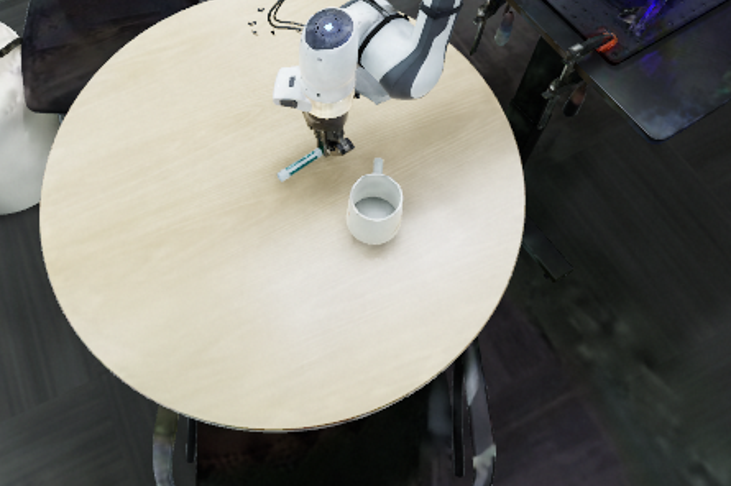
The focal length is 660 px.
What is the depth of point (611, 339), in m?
1.759
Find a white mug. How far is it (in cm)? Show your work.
Location: (376, 194)
Opposite edges: (374, 161), (374, 244)
Span in the image = 244 - 161 = 83 px
Actual span: about 14.9 cm
Distance from the camera = focal length * actual span / span in the image = 660 * 14.9 / 83 = 118.5 cm
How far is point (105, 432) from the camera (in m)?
1.747
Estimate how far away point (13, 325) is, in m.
1.905
